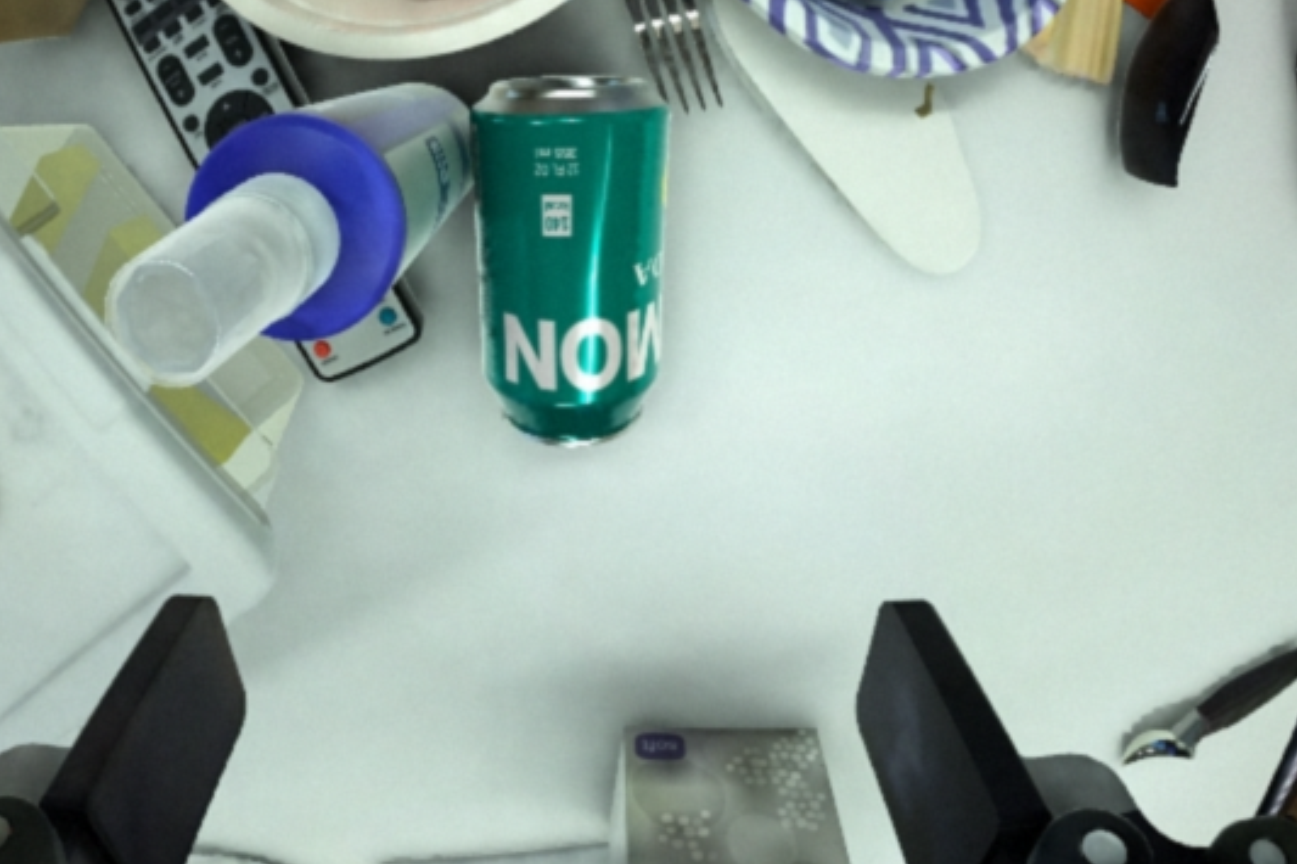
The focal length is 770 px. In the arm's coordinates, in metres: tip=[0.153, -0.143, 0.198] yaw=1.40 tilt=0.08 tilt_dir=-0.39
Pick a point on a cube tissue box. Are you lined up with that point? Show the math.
Cube tissue box: at (770, 845)
Where the gripper would land: (573, 291)
Gap right in the image: about 0.100 m
Gap up in the image: about -0.275 m
Image right, in the arm's axes = (cos(yaw), sin(yaw)) = (cos(1.40), sin(1.40)) = (0.170, 0.985)
Image up, in the arm's axes = (-sin(yaw), cos(yaw)) = (-0.985, 0.170)
Move = gap right * image right + gap up * image up = 0.100 * (0.170, 0.985) + (-0.275) * (-0.985, 0.170) = (0.288, 0.052) m
Goal = tip + move = (0.153, -0.143) + (0.288, 0.052) = (0.441, -0.091) m
Length of the move = sqrt(0.288^2 + 0.052^2) = 0.293 m
Lined up (within 0.02 m)? 0.293 >= 0.02, so no
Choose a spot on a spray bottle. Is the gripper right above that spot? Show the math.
Spray bottle: at (319, 169)
Where the gripper would land: (573, 291)
Gap right in the image: about -0.048 m
Gap up in the image: about 0.052 m
Image right, in the arm's axes = (cos(yaw), sin(yaw)) = (cos(1.40), sin(1.40)) = (0.170, 0.985)
Image up, in the arm's axes = (-sin(yaw), cos(yaw)) = (-0.985, 0.170)
Move = gap right * image right + gap up * image up = -0.048 * (0.170, 0.985) + 0.052 * (-0.985, 0.170) = (-0.059, -0.038) m
Goal = tip + move = (0.153, -0.143) + (-0.059, -0.038) = (0.094, -0.181) m
Length of the move = sqrt((-0.059)^2 + (-0.038)^2) = 0.070 m
Lined up (within 0.02 m)? 0.070 >= 0.02, so no
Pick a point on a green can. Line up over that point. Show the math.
Green can: at (548, 361)
Where the gripper would land: (573, 291)
Gap right in the image: about -0.007 m
Gap up in the image: about -0.024 m
Image right, in the arm's axes = (cos(yaw), sin(yaw)) = (cos(1.40), sin(1.40)) = (0.170, 0.985)
Image up, in the arm's axes = (-sin(yaw), cos(yaw)) = (-0.985, 0.170)
Move = gap right * image right + gap up * image up = -0.007 * (0.170, 0.985) + (-0.024) * (-0.985, 0.170) = (0.022, -0.011) m
Goal = tip + move = (0.153, -0.143) + (0.022, -0.011) = (0.175, -0.154) m
Length of the move = sqrt(0.022^2 + (-0.011)^2) = 0.025 m
Lined up before the move (within 0.02 m)? 0.025 >= 0.02, so no
